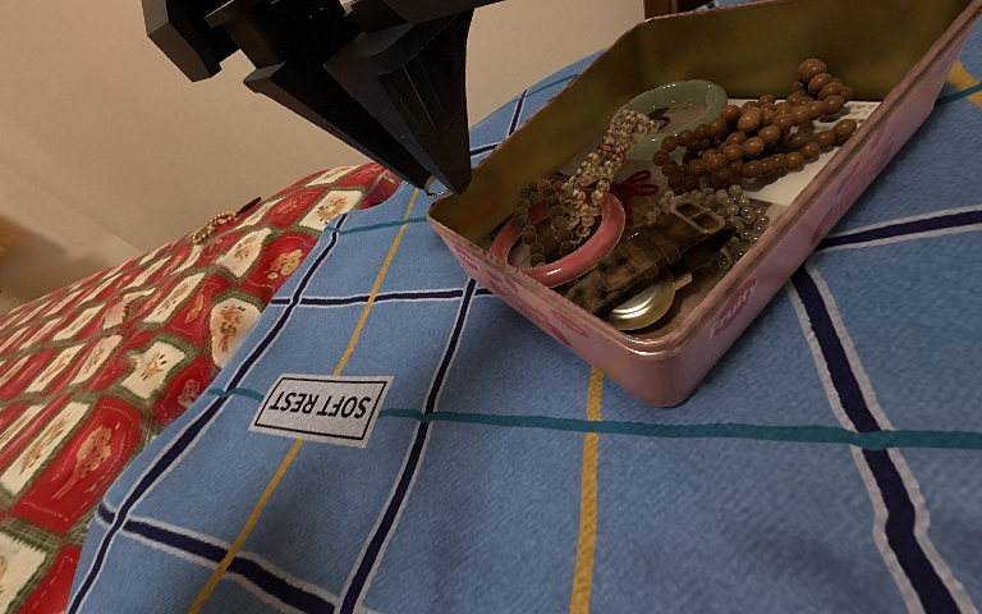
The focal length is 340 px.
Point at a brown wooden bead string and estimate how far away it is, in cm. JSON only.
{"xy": [758, 149], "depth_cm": 15.5}
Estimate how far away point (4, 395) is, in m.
0.53
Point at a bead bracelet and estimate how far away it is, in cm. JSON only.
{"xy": [551, 197], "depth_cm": 19.1}
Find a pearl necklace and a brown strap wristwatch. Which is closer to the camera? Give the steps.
Pearl necklace: pixel (606, 152), depth ≈ 20.1 cm
Brown strap wristwatch: pixel (632, 271), depth ≈ 13.6 cm
Comparison: 13.6 < 20.1
Closer to the camera: brown strap wristwatch
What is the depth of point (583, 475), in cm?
12.7
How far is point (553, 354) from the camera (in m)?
0.17
